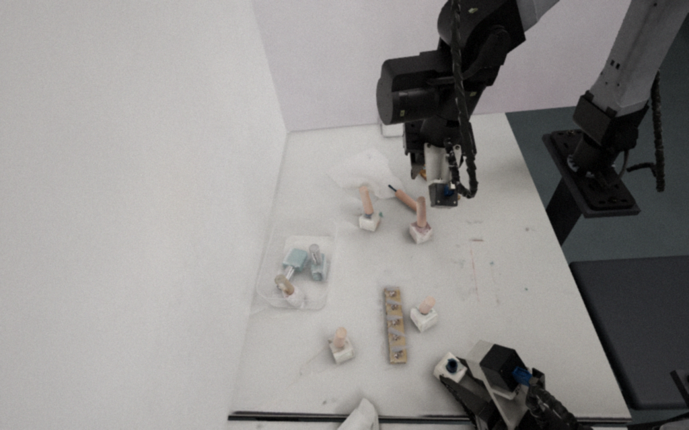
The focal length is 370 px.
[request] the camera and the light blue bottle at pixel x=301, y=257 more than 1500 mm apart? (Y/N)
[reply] N
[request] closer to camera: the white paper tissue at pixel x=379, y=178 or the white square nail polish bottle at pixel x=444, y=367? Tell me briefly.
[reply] That's the white square nail polish bottle.
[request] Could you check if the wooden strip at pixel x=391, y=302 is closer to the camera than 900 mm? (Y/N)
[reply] Y
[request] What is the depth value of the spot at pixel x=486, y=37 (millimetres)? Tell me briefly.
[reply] That's 367 mm.
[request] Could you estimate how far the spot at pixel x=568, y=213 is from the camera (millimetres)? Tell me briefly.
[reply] I'd say 737 mm.
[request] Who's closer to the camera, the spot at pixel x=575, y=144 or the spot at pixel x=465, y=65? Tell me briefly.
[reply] The spot at pixel x=465, y=65, by the look of it.
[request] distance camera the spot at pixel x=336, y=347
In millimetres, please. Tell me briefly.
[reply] Depth: 494 mm.
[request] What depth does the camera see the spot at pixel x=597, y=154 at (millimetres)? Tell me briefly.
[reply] Its depth is about 613 mm.
